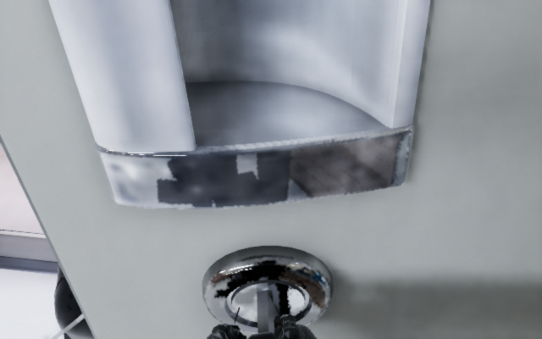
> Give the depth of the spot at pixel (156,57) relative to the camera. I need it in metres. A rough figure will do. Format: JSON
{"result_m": 0.07}
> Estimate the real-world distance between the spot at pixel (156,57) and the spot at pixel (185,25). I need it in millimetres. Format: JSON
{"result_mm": 15}
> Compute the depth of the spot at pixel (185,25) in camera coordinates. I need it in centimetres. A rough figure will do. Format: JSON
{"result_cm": 9}
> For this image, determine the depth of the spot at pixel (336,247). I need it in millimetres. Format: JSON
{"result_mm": 103}
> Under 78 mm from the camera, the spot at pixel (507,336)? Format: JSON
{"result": false}
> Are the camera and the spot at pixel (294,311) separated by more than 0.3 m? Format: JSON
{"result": false}
